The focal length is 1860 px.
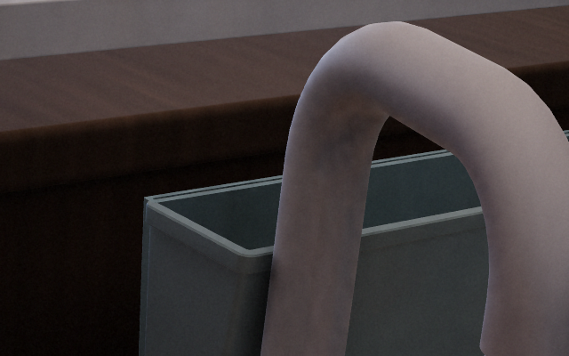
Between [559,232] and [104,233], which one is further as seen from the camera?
[104,233]

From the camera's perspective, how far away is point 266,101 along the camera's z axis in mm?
795

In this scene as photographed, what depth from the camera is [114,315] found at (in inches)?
31.21

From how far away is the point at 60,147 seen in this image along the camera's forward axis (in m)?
0.728

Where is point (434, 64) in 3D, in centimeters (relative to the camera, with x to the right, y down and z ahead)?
(3.9, -2.9, 48.1)

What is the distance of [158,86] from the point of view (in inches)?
31.35

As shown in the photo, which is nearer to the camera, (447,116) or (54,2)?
(447,116)

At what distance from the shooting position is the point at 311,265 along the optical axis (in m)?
0.548

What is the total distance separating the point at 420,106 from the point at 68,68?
35.5 cm

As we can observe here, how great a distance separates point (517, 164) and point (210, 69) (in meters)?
0.397

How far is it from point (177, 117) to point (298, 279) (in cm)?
22.5

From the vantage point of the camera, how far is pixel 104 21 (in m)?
0.561

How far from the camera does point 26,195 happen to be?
743mm

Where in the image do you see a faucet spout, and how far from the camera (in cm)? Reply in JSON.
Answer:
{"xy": [391, 83], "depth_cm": 49.2}

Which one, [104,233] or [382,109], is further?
[104,233]

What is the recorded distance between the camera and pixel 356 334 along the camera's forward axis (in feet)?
2.007

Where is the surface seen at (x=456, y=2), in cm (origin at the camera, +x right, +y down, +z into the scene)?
(6.1, -6.2, 66.1)
